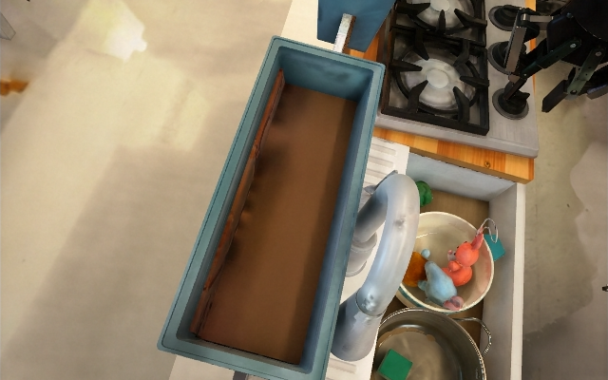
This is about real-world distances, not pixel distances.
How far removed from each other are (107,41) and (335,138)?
3.833ft

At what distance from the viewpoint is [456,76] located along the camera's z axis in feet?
1.751

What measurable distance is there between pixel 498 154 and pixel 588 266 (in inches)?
32.55

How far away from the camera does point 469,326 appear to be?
0.508 metres

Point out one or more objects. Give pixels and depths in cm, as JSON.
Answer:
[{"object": "teal planter box", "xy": [241, 293], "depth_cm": 29.0}, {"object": "pink toy", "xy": [462, 256], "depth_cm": 47.9}, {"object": "green block", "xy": [389, 363], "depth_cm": 46.3}, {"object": "gray faucet spout", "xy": [392, 193], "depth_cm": 24.2}, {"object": "light blue brown toy", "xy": [446, 296], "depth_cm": 46.1}]

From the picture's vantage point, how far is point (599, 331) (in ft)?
3.367

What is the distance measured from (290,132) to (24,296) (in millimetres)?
906

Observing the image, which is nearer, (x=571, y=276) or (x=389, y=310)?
(x=389, y=310)

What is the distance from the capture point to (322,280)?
0.963ft

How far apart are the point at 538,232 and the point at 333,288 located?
3.539ft

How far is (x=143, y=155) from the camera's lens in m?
1.095

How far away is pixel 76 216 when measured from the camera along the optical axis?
3.311ft

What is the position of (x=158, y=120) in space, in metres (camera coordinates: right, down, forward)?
(-0.420, -0.201, 1.144)

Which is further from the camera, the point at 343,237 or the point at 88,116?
the point at 88,116

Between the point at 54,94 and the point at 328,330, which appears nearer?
the point at 328,330

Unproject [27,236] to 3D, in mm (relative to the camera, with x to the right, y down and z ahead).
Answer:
(-681, 113, 977)

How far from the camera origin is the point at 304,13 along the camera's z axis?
1368 mm

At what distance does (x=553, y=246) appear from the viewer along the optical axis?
3.640 feet
